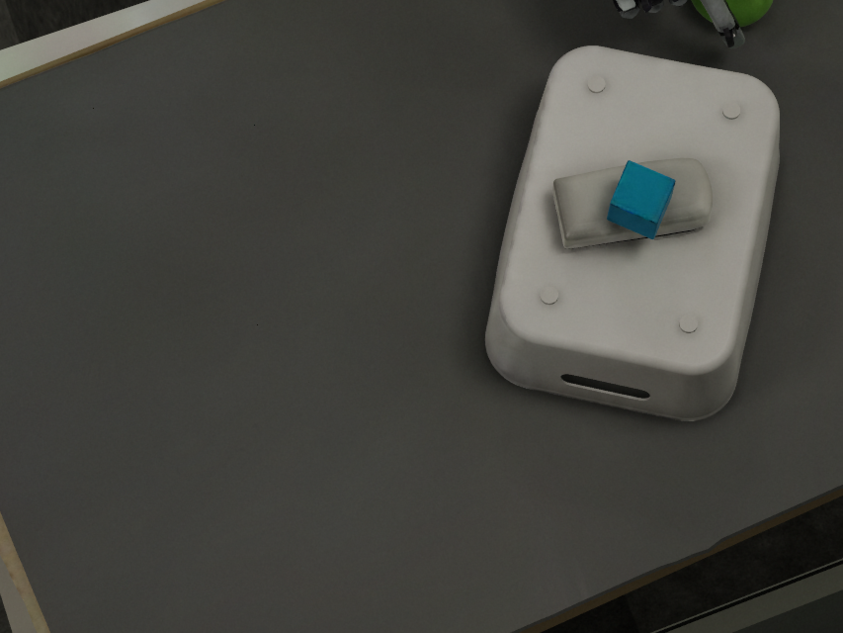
the white plastic bin at x=678, y=326 → the blue cube at x=631, y=199 length: 0.4 ft
the white plastic bin at x=678, y=326 z distance from camera: 6.9 ft
